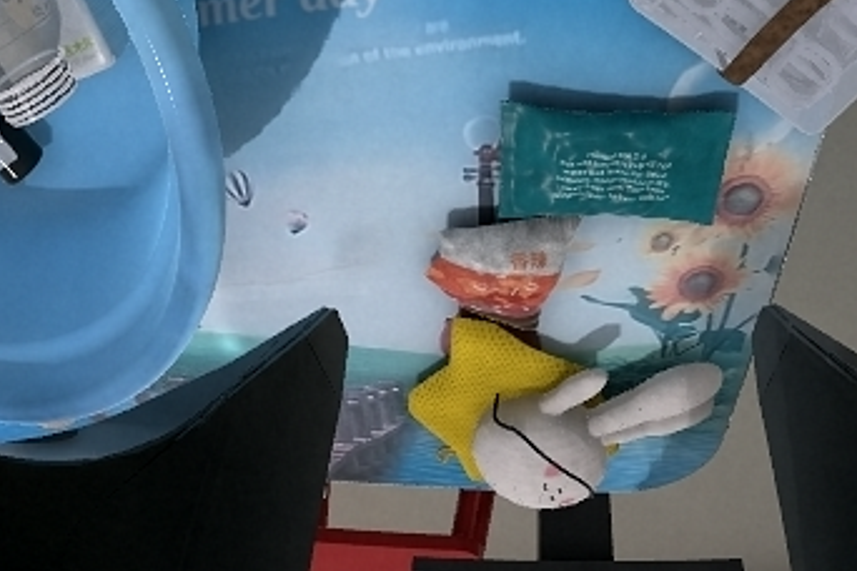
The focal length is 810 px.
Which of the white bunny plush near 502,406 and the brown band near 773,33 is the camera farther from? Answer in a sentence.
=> For the white bunny plush near 502,406 versus the brown band near 773,33, the deeper object is the white bunny plush.
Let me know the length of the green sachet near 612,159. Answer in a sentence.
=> The longest side of the green sachet near 612,159 is approximately 83 mm.
